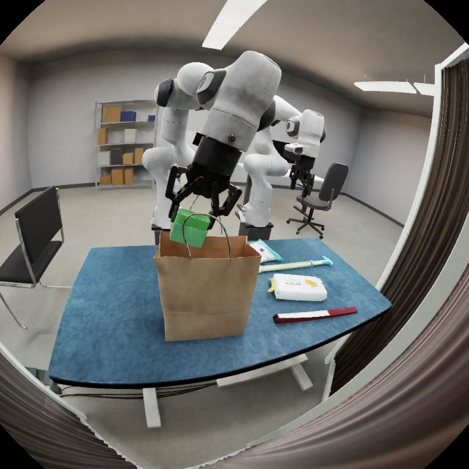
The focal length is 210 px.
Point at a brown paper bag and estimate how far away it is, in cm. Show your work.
Location: (202, 290)
Opposite edges: (158, 281), (259, 268)
Apparent span = sqrt((259 - 158)^2 + (281 - 268)^2) = 102 px
Actual span ≈ 20.6 cm
Depth = focal length * actual span / apparent span = 210 * 20.6 / 102 = 42.4 cm
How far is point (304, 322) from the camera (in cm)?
58.0
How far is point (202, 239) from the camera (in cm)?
38.3
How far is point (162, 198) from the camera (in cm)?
92.8
